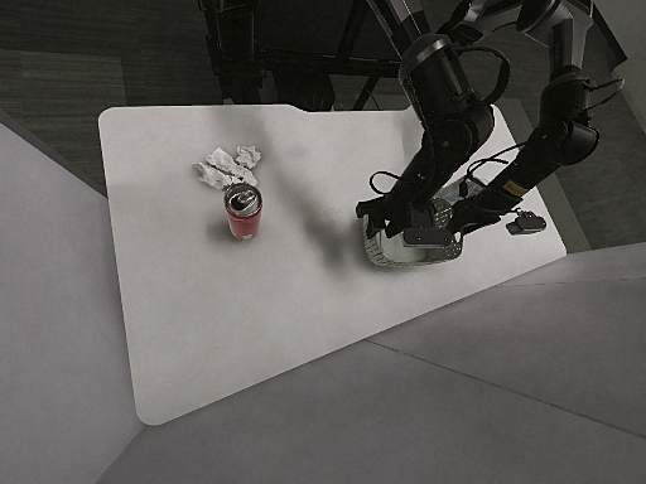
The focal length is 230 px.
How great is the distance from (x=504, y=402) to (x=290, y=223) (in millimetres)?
429

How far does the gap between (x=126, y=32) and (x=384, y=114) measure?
1658mm

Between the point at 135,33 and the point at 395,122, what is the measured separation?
5.488ft

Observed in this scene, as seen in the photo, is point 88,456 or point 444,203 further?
point 444,203

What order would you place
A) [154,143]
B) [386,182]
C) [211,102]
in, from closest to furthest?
1. [154,143]
2. [386,182]
3. [211,102]

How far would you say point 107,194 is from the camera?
1.393 feet

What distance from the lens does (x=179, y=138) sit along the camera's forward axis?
48.9 centimetres

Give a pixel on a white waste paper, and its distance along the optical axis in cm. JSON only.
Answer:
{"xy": [208, 177], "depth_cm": 46.3}

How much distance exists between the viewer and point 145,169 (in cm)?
45.4

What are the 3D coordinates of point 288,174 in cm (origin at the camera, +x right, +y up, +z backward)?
(-8.2, 16.0, -54.1)

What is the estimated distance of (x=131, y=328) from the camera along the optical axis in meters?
0.386

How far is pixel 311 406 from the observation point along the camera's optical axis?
0.934 feet

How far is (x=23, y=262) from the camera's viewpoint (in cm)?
24.1

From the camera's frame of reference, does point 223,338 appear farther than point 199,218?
No

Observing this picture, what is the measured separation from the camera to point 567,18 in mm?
365

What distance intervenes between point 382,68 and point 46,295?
0.942 m

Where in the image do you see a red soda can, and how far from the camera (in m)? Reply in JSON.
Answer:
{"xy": [240, 201], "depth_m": 0.345}

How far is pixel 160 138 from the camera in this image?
0.478 m

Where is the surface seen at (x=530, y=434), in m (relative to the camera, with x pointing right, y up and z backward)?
(0.146, -0.135, -0.161)
